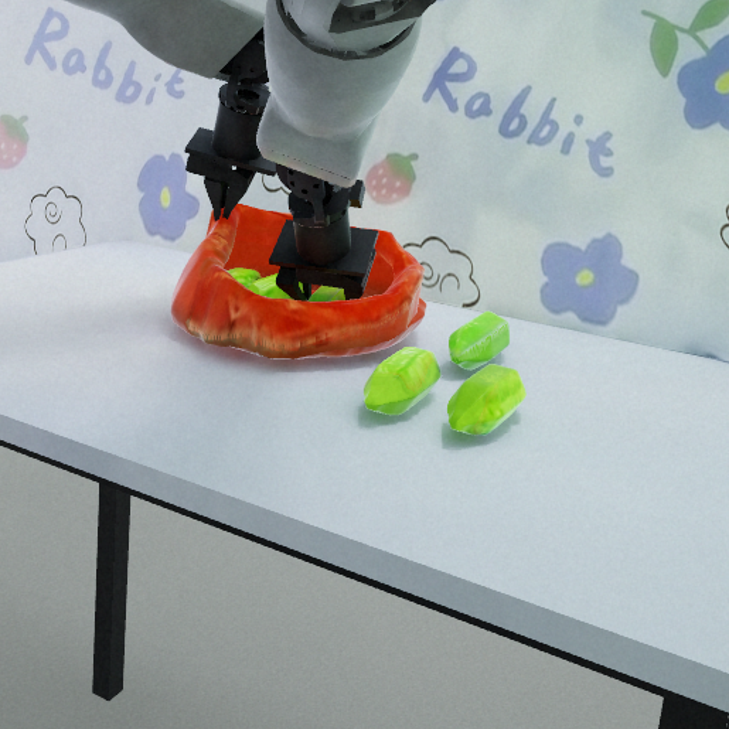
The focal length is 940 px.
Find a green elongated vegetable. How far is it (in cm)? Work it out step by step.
Pixel: (480, 334)
Edges: (467, 322), (491, 359)
Apparent size = √((491 − 467)² + (359 − 322)²) = 44 px
Real size ≈ 4.3 cm
Distance = focal length × real size ÷ apparent size = 940 × 4.3 ÷ 44 = 91.9 cm
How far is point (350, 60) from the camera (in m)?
0.59
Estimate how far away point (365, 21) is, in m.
0.55
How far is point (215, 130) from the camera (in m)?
1.02
